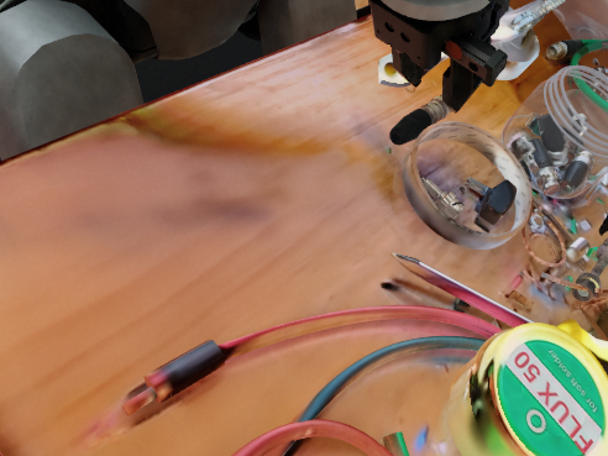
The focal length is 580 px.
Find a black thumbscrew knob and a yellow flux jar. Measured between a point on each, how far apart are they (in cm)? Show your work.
Black thumbscrew knob: at (497, 203), depth ≈ 34.9 cm
Yellow flux jar: at (464, 386), depth ≈ 27.2 cm
Gap across the image ≈ 9.9 cm
Depth gap = 34.9 - 27.2 = 7.7 cm
Straight-line distance = √(gap across the image² + depth gap²) = √(9.9² + 7.7²) = 12.5 cm
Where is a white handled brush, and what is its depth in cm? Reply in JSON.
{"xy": [517, 27], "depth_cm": 40.9}
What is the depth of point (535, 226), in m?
0.367
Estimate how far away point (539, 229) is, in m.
0.371
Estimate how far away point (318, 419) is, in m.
0.250
